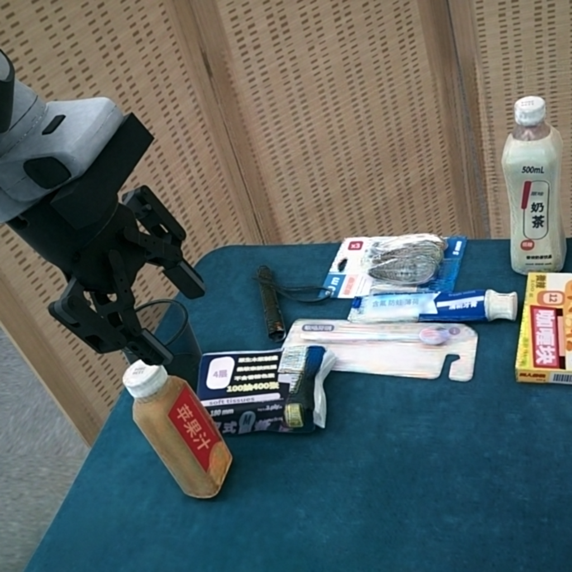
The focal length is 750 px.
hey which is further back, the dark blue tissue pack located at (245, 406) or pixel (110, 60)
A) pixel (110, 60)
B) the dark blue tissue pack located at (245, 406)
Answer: A) pixel (110, 60)
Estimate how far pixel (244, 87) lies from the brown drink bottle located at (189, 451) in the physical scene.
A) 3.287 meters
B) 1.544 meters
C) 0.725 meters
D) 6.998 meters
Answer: C) 0.725 meters
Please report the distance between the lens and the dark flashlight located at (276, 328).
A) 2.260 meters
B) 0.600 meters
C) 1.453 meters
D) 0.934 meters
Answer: D) 0.934 meters
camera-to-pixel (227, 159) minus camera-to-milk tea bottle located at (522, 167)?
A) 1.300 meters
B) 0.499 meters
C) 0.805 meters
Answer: B) 0.499 meters
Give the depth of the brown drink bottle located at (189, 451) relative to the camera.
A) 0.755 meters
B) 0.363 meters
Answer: A) 0.755 meters
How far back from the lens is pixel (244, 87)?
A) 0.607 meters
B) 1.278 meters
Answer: B) 1.278 meters
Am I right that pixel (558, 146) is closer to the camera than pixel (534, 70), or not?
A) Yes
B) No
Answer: A) Yes
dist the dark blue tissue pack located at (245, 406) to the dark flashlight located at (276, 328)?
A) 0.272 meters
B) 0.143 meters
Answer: B) 0.143 meters
